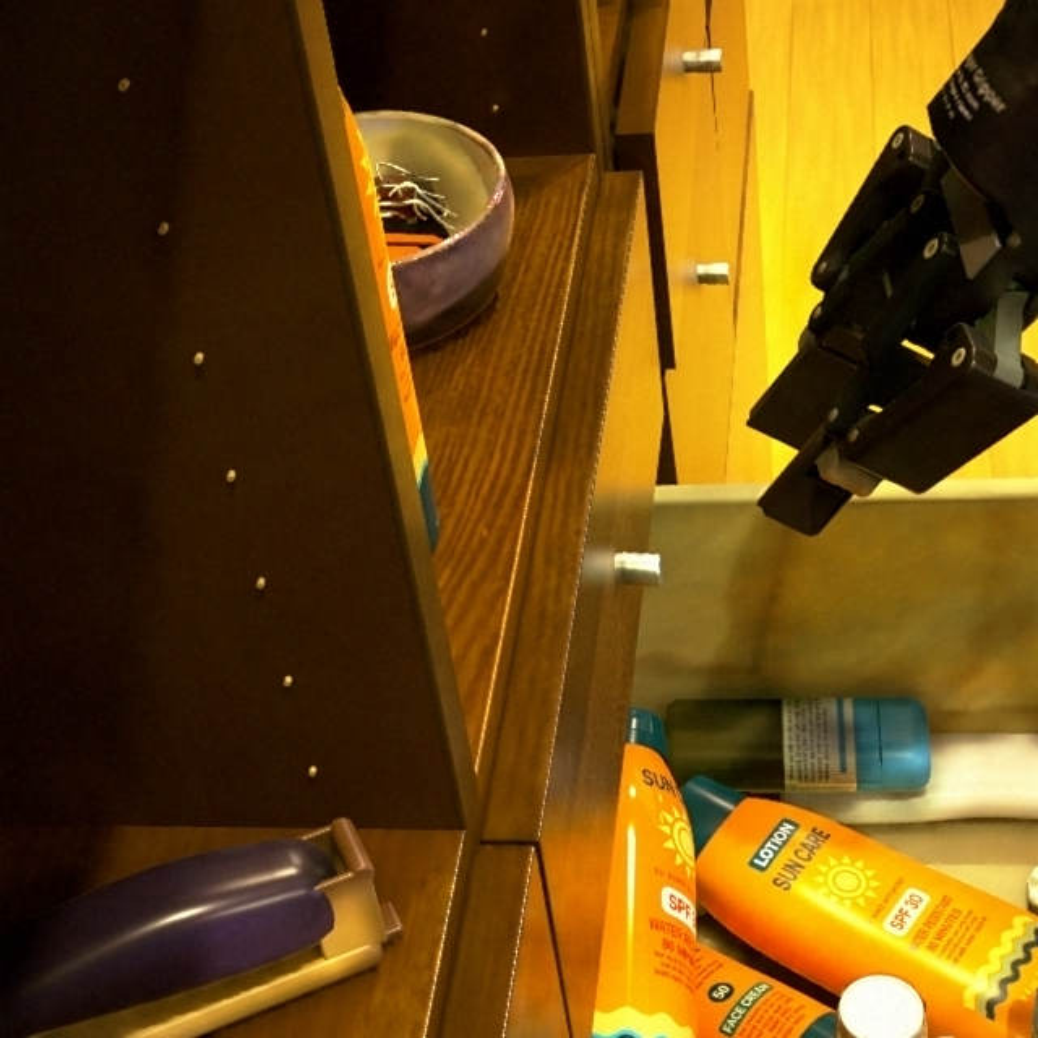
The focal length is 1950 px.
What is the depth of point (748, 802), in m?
0.86
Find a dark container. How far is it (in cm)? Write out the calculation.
Pixel: (748, 754)
Edge pixels: (798, 697), (798, 791)
Apparent span = 791 - 697 = 94 px
Actual span ≈ 4.3 cm
Depth = focal length × actual span / apparent span = 1950 × 4.3 / 94 = 89.2 cm
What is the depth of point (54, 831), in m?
0.52
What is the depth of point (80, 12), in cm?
36.7
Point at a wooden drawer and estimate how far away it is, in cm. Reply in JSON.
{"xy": [570, 834], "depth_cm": 57.2}
